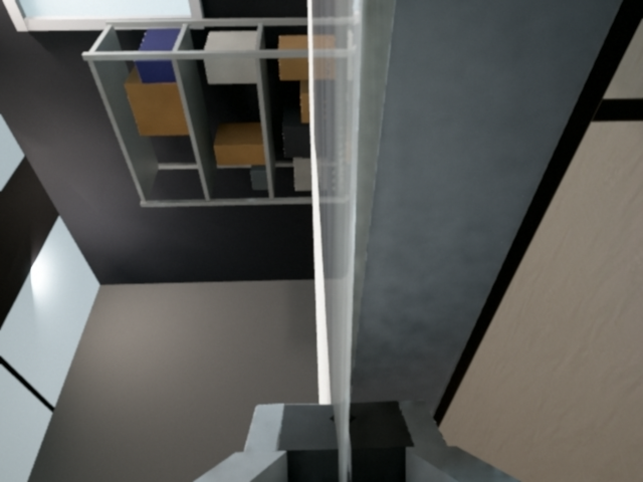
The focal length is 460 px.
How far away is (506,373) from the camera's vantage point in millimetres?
1624

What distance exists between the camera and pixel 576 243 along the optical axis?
118.2 centimetres

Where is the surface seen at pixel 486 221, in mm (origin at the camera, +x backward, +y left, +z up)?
(-66, -24, 3)

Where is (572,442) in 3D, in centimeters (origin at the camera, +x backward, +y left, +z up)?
(-122.2, -67.1, -53.9)

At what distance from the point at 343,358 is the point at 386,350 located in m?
0.041

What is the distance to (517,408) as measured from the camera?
154.3 centimetres

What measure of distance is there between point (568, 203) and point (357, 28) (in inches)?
53.23

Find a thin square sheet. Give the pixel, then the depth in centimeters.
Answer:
(345,208), 4.5 centimeters

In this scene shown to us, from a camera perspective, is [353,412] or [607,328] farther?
[607,328]

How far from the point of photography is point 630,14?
92mm

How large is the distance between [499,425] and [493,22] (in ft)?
6.262

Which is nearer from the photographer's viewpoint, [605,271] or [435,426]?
[435,426]

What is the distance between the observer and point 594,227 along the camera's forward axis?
3.626 ft

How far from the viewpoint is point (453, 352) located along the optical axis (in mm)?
94

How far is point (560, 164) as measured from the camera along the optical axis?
0.392 feet

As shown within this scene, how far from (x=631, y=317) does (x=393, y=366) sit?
3.640 feet

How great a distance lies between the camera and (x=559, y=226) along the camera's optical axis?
4.137 feet

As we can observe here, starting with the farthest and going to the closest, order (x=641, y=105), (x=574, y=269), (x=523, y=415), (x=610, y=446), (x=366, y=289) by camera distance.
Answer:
(x=523, y=415)
(x=574, y=269)
(x=610, y=446)
(x=641, y=105)
(x=366, y=289)
